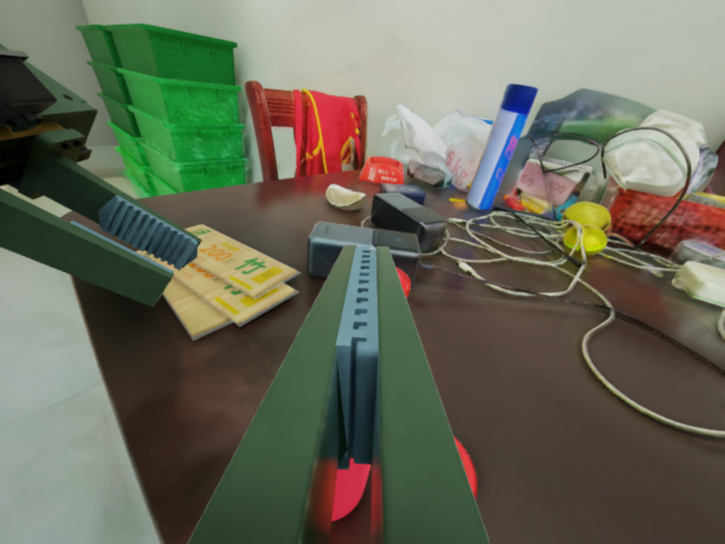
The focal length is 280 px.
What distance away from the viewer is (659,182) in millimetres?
464

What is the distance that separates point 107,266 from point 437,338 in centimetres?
25.0

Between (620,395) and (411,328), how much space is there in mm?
305

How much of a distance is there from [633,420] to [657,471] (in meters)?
0.039

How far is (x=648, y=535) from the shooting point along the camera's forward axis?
0.163 metres

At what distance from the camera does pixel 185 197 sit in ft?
1.607

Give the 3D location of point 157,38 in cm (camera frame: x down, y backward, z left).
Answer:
(-95.2, -115.9, 83.7)

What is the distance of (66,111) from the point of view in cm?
16.1

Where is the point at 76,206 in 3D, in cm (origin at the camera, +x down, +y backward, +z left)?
(-3.7, -15.8, 15.9)

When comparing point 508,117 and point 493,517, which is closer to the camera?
point 493,517

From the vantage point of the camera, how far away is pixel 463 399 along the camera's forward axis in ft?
0.732

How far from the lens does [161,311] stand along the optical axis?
264 millimetres

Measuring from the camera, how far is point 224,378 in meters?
0.214

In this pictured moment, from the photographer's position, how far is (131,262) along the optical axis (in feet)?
0.448

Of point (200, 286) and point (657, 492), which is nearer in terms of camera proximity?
point (657, 492)

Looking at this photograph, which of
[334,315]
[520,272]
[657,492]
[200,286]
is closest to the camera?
[334,315]

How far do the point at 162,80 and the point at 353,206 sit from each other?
1293mm
